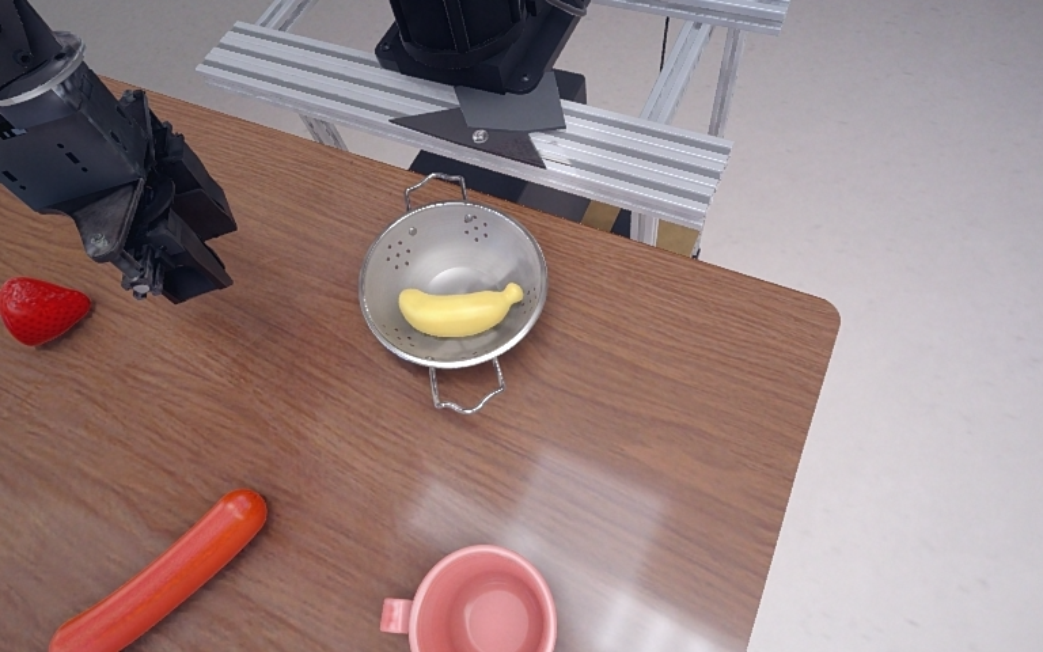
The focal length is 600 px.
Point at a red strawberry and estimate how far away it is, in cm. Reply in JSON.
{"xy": [35, 300], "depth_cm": 36.6}
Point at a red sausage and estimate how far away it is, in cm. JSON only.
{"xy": [217, 541], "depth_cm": 29.5}
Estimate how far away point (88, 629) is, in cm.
28.4
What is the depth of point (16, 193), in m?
0.232
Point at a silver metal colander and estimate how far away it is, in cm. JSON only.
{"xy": [484, 261], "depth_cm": 36.0}
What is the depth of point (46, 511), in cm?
33.9
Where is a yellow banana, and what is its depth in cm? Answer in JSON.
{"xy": [451, 323], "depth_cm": 32.8}
